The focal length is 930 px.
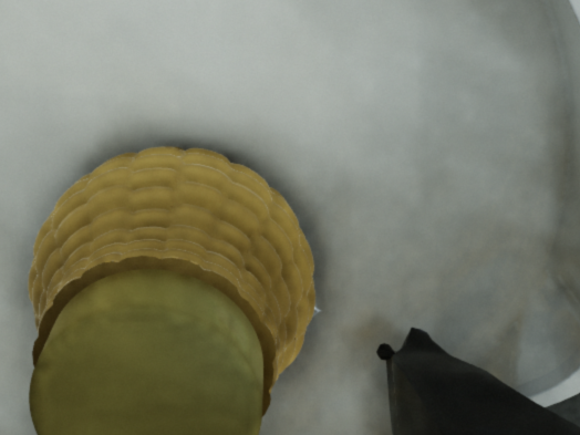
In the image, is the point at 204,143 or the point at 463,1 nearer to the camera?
the point at 463,1

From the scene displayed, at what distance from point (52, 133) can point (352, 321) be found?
5.1 centimetres

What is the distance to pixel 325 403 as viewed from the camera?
0.456 ft

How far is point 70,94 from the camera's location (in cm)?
12.3

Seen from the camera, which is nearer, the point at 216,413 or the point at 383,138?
the point at 216,413

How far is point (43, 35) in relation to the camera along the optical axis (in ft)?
0.388

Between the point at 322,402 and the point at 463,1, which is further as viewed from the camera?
the point at 322,402

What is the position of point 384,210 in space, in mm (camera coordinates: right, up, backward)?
(13, 1, -131)

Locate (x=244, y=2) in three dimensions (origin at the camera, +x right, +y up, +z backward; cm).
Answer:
(-0.6, 2.7, -11.7)

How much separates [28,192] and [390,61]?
54mm

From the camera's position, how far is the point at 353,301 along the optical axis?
0.449 feet

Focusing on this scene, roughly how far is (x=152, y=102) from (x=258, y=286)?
3.0cm

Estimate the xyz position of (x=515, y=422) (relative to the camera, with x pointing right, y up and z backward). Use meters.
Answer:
(0.021, -0.020, -0.090)

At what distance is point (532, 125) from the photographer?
111 mm

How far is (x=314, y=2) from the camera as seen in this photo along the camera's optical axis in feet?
0.382

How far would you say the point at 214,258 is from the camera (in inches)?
4.30

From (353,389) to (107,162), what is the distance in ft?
0.161

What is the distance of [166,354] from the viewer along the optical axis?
10.0 centimetres

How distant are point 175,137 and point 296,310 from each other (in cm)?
2.9

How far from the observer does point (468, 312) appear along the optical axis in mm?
127
